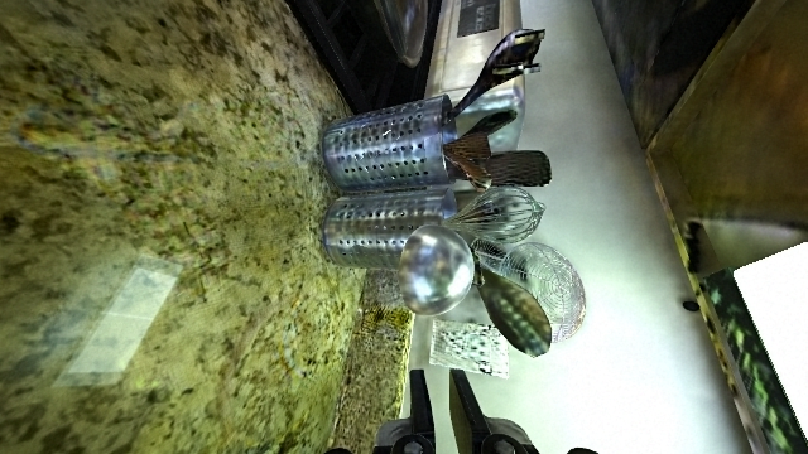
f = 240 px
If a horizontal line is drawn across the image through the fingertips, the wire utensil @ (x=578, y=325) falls above it.
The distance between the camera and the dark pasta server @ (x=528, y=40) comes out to 30.0 cm.
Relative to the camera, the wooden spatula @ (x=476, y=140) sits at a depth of 33.0 cm.
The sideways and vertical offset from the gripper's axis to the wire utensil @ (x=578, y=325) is 22.1 cm to the right and 5.5 cm down.
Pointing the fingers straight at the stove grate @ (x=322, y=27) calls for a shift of 12.7 cm to the left and 35.5 cm up.
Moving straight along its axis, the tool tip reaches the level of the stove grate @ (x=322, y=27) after 21.6 cm.
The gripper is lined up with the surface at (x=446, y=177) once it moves 4.1 cm to the right and 14.5 cm up.
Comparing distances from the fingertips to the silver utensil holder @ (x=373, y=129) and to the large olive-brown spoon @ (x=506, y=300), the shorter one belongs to the large olive-brown spoon.
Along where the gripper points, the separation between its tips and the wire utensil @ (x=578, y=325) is 21.8 cm.
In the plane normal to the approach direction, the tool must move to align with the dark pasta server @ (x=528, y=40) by 13.9 cm to the right and 30.9 cm up.
